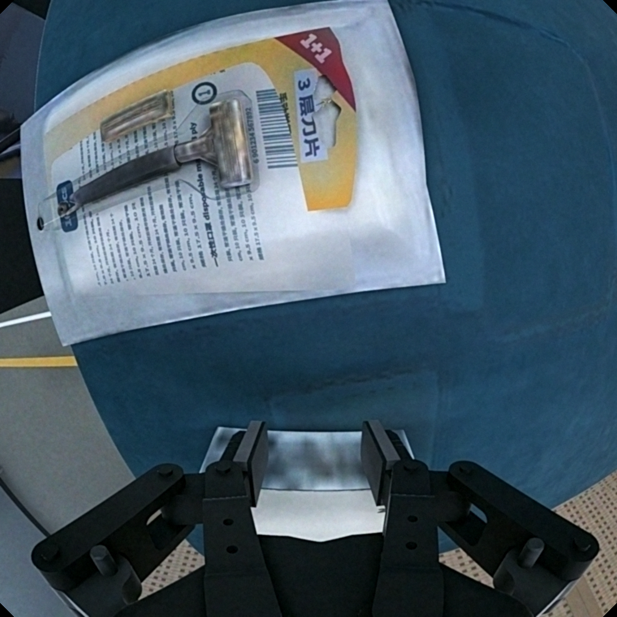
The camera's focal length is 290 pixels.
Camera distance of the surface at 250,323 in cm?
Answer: 15.2
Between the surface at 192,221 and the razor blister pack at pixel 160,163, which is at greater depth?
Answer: surface at 192,221
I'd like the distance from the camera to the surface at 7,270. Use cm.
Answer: 18.6
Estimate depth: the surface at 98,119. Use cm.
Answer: 10.9
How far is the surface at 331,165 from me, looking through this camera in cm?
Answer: 11.9
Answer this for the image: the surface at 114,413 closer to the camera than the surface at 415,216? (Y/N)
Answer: N.
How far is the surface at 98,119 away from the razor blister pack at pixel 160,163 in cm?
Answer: 6.5
